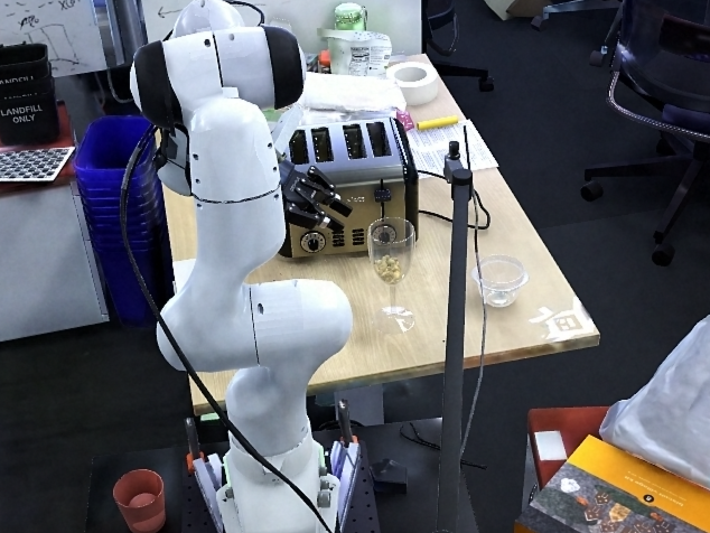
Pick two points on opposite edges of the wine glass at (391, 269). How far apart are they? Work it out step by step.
Physical size ~ 22.0 cm
Edges: (391, 217), (391, 334)
Size in pixels = 334 - 217 = 117 px
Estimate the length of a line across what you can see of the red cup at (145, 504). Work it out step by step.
Physical size ~ 10.1 cm
Edges: (129, 472), (158, 530)
Size in pixels = sqrt((158 - 129)**2 + (530 - 472)**2) = 65 px
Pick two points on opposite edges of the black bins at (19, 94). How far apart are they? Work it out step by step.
Physical size ~ 26.6 cm
Edges: (9, 46), (30, 143)
Size in pixels = sqrt((30 - 9)**2 + (143 - 46)**2) = 99 px
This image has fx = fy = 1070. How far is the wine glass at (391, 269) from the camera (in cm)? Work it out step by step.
Depth = focal length * physical size / size in pixels = 1070 * 22.0 / 117 = 201.2 cm
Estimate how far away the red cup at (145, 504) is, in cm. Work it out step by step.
Depth = focal length * physical size / size in pixels = 1070 * 10.1 / 65 = 166.3 cm
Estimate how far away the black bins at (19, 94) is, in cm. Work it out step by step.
Depth = focal length * physical size / size in pixels = 1070 * 26.6 / 99 = 287.5 cm
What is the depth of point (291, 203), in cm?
179.9
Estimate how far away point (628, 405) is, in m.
1.884
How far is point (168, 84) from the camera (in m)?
1.292
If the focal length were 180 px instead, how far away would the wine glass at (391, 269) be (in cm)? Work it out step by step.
Depth = focal length * physical size / size in pixels = 180 * 22.0 / 117 = 33.8 cm
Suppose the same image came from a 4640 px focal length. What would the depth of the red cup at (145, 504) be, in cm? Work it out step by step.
Depth = focal length * physical size / size in pixels = 4640 * 10.1 / 65 = 721.0 cm
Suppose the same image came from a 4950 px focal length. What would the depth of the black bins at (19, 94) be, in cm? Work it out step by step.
Depth = focal length * physical size / size in pixels = 4950 * 26.6 / 99 = 1330.0 cm
